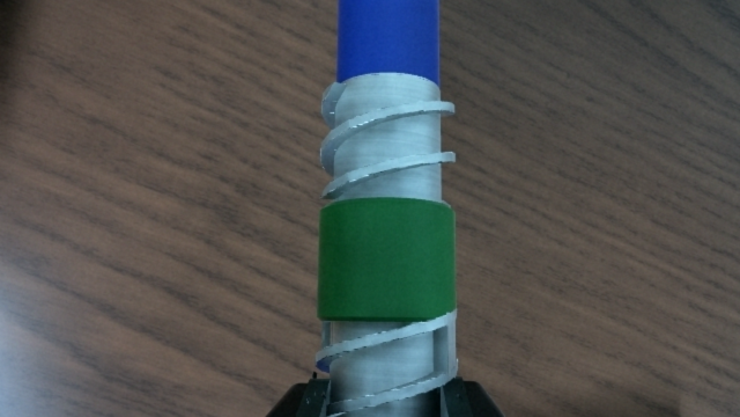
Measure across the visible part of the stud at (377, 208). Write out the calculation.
Physical size ≈ 1.8 cm
Opposite edges: (322, 208), (450, 208)
Apparent size = 450 − 322 = 128 px
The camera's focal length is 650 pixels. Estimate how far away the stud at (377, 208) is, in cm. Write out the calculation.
Distance from the camera = focal length × physical size ÷ apparent size = 650 × 1.8 ÷ 128 = 9.1 cm
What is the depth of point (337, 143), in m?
0.093
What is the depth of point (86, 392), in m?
0.227
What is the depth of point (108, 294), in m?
0.225
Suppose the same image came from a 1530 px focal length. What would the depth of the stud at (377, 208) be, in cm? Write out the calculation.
Distance from the camera = focal length × physical size ÷ apparent size = 1530 × 1.8 ÷ 128 = 21.5 cm
